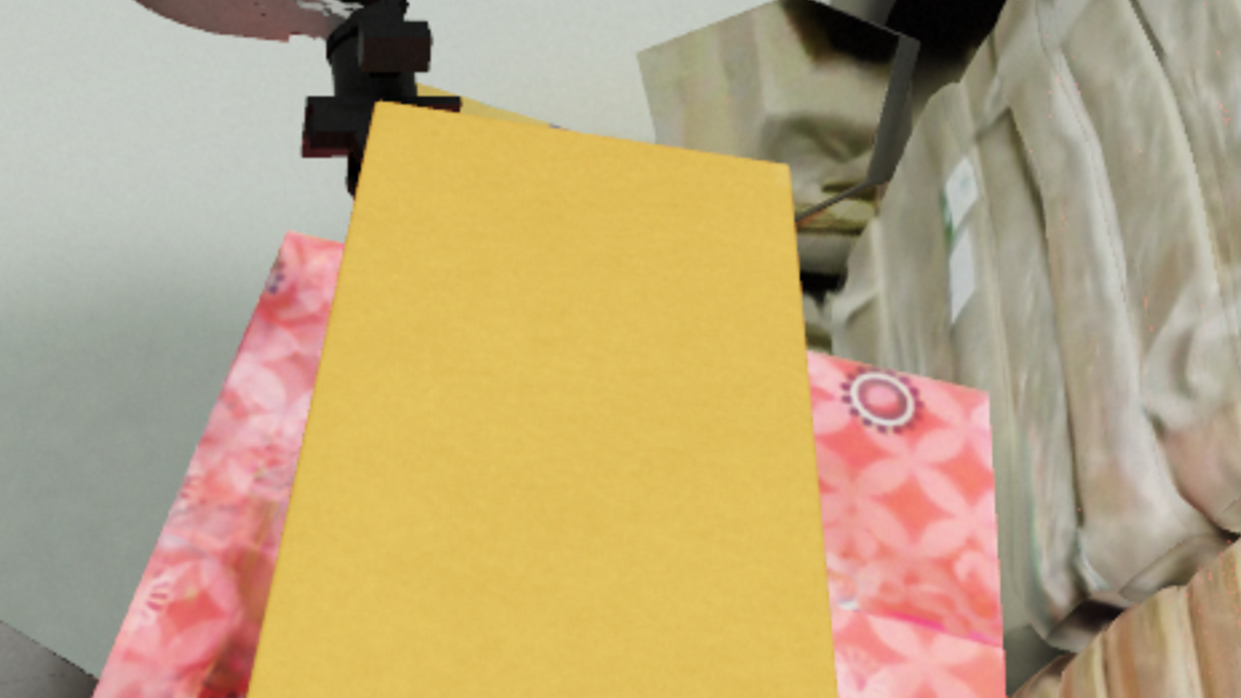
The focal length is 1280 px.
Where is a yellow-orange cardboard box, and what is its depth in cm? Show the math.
Position in the image: (482, 522)
Edges: (270, 590), (833, 660)
Size in the image = √((833 − 270)² + (660 − 590)²) = 567 px
Actual size ≈ 22.8 cm
Distance from the camera = focal length × actual size / size in the image = 1280 × 22.8 / 567 = 51.5 cm
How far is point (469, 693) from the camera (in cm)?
48.9
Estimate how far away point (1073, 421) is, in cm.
106.4
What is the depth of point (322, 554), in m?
0.518
